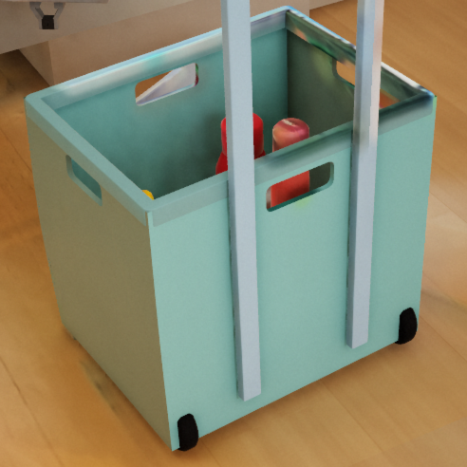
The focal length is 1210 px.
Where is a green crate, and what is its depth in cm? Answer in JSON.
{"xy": [209, 256], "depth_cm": 132.4}
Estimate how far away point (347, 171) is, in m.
1.369
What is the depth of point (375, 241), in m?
1.462
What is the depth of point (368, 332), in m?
1.553
